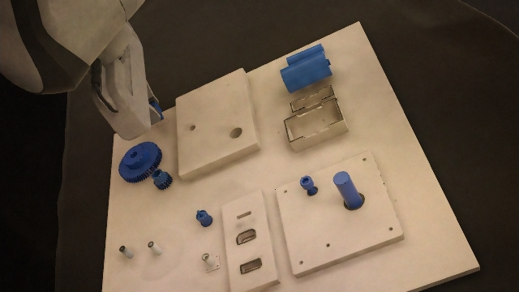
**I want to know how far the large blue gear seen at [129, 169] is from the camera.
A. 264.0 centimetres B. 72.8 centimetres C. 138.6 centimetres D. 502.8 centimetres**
B. 72.8 centimetres

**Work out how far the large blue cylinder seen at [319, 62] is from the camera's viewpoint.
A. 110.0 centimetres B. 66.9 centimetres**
B. 66.9 centimetres

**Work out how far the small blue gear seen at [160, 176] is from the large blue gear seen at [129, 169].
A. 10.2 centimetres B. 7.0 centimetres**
B. 7.0 centimetres

